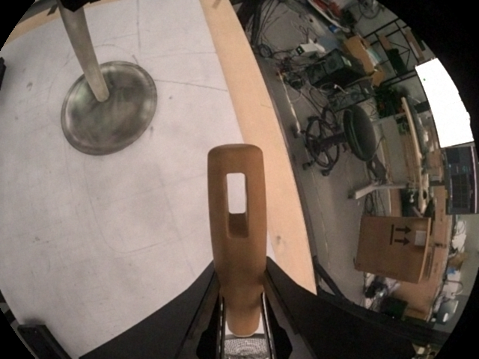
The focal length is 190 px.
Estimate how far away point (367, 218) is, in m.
1.36
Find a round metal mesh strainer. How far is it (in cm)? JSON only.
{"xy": [240, 291], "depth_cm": 7.1}
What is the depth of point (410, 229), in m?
0.96
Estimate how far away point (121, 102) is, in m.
0.19
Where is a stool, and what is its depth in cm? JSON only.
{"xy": [357, 123], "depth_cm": 77.3}
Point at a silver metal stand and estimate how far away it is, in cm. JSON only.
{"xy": [104, 108], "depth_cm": 17.8}
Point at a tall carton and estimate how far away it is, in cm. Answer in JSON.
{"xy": [396, 253], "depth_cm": 103.1}
